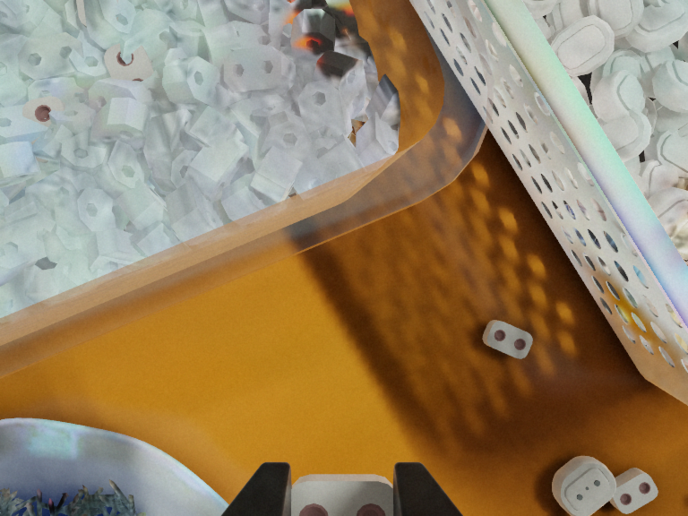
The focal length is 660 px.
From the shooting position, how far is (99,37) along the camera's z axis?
174mm

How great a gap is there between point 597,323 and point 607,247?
0.07 metres

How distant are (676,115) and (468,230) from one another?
0.09 metres

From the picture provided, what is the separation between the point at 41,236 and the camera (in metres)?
0.17

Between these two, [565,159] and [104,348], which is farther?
[104,348]

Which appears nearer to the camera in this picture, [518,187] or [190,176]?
[190,176]

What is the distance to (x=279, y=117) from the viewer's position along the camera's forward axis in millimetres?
161

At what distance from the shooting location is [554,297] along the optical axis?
0.867 ft

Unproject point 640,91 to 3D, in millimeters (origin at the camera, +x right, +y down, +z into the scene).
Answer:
(111, -62, 248)

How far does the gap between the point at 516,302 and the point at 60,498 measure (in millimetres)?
191

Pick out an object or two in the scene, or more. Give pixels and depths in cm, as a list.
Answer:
- clear plastic box (399, 40): 14.7 cm
- small light-grey block (503, 339): 25.5 cm
- white perforated basket (665, 263): 15.3 cm
- white plastic housing (575, 485): 24.9 cm

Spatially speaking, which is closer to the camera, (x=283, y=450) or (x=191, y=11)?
(x=191, y=11)

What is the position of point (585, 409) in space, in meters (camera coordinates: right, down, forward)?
(0.096, 0.060, 0.263)

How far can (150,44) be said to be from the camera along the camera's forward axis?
177 mm

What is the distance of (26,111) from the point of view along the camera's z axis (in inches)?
6.85

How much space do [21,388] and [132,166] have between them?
13.7 centimetres

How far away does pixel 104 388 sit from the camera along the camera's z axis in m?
0.26

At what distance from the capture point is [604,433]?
0.26 meters
